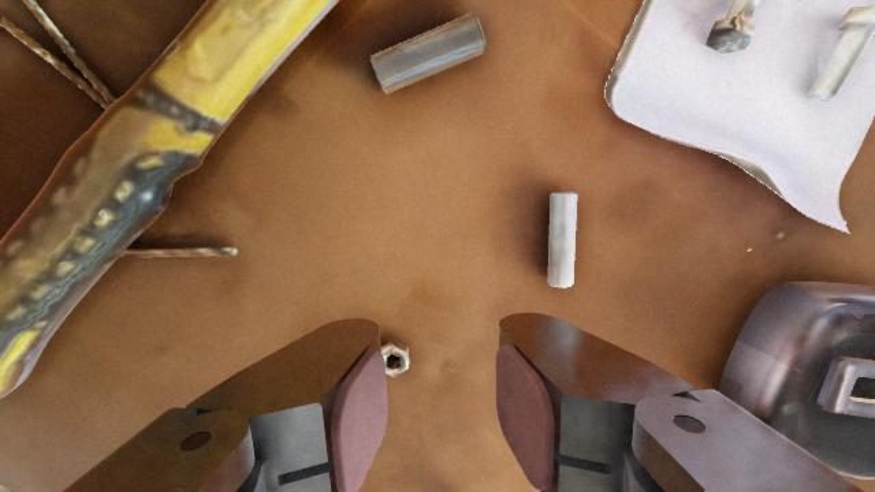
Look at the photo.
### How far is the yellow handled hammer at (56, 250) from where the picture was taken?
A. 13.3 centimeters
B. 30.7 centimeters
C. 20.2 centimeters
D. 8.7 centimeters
A. 13.3 centimeters

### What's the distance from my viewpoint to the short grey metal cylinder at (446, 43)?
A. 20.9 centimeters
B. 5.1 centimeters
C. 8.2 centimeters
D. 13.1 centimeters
D. 13.1 centimeters

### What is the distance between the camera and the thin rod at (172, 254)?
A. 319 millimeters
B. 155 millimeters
B. 155 millimeters

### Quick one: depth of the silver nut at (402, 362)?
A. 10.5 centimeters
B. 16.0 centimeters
B. 16.0 centimeters

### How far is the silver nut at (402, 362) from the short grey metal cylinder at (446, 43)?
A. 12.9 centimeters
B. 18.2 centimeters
A. 12.9 centimeters

